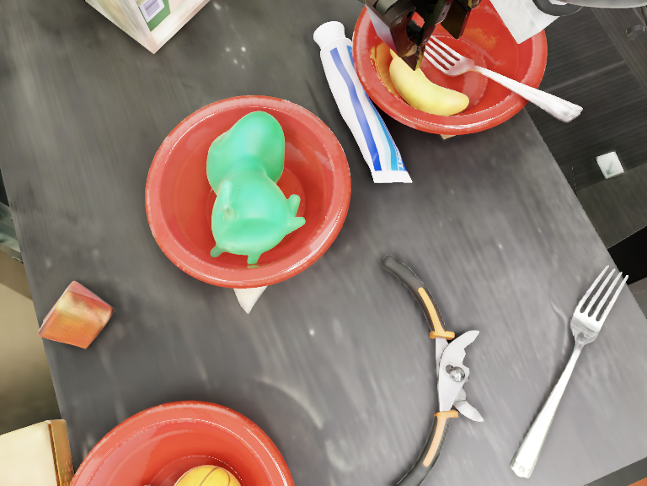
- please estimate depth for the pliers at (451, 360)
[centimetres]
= 45.4
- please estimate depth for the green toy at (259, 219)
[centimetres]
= 41.5
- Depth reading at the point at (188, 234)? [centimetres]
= 47.5
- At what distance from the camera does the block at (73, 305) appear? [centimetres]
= 45.5
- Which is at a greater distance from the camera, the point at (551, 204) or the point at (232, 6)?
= point at (232, 6)
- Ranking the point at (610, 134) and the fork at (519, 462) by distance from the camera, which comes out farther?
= point at (610, 134)
